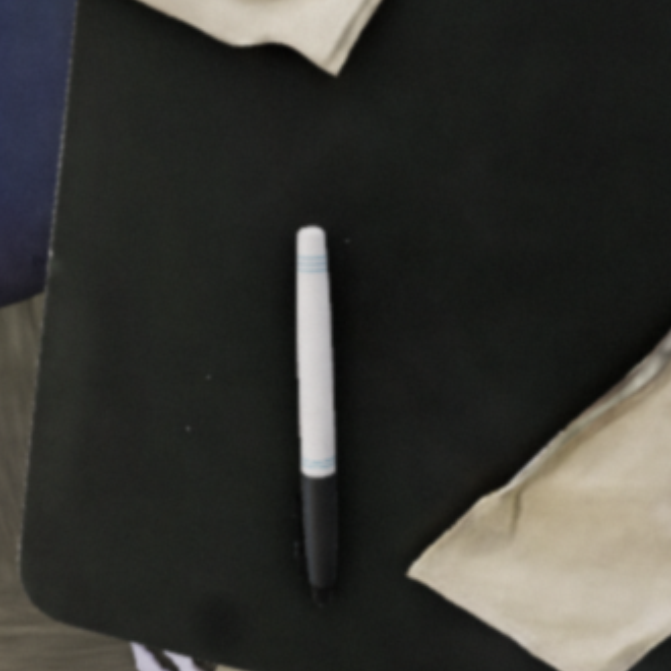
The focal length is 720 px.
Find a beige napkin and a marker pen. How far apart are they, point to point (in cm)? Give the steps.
Beige napkin: pixel (602, 556), depth ≈ 28.0 cm
Marker pen: pixel (316, 340), depth ≈ 23.9 cm
Offset across the image ≈ 13.4 cm
Depth offset = 28.0 − 23.9 = 4.1 cm
Distance = √(offset across the image² + depth offset²) = √(13.4² + 4.1²) = 14.0 cm
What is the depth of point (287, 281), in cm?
24.4
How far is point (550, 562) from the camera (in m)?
0.28
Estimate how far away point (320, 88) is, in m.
0.22
